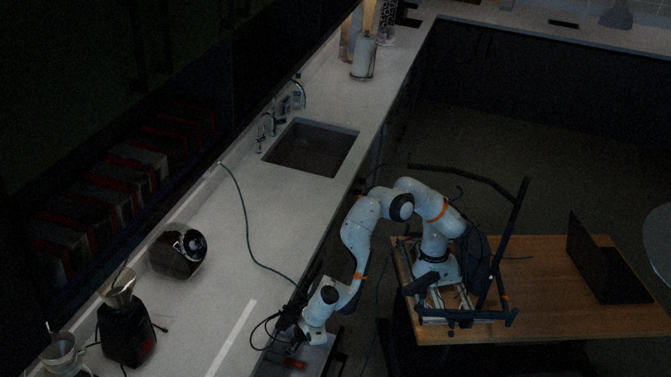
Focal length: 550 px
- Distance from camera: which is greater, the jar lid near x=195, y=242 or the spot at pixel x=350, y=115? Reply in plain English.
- Depth comparison of the jar lid near x=195, y=242 and the spot at pixel x=350, y=115: the farther is the spot at pixel x=350, y=115.
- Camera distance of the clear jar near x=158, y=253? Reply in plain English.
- The clear jar near x=158, y=253 is at a depth of 7.0 feet.
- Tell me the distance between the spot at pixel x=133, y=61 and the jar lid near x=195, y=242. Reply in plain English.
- The distance from the spot at pixel x=133, y=61 to the jar lid near x=195, y=242 is 3.3 feet.
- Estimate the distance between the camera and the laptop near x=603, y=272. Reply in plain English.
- The range from the camera to the laptop near x=603, y=272 is 7.8 feet.
